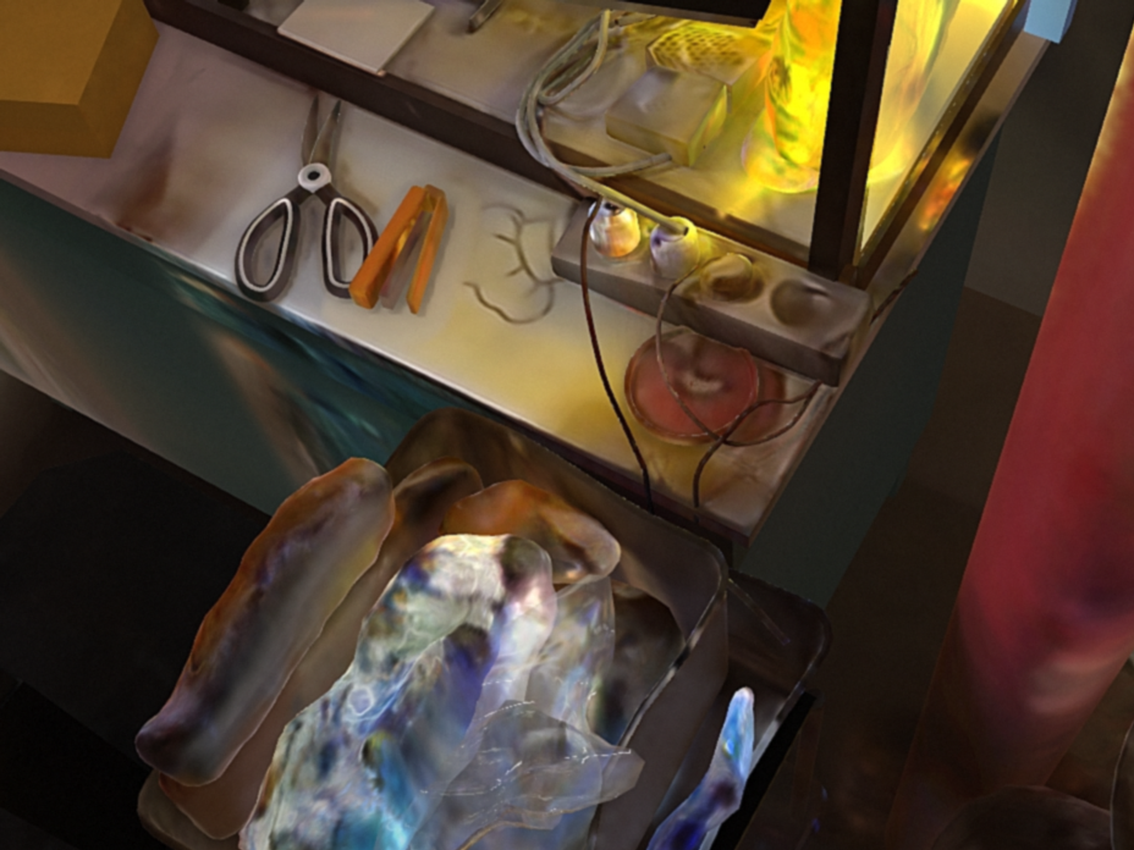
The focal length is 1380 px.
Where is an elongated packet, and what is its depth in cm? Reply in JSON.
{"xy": [347, 528], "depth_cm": 71.9}
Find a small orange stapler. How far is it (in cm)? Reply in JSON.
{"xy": [400, 259], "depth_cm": 94.7}
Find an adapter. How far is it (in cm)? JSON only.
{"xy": [651, 110], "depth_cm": 93.1}
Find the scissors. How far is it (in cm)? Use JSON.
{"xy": [285, 207], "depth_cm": 98.7}
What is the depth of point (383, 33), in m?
1.015
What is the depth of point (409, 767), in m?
0.652
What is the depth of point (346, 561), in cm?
73.6
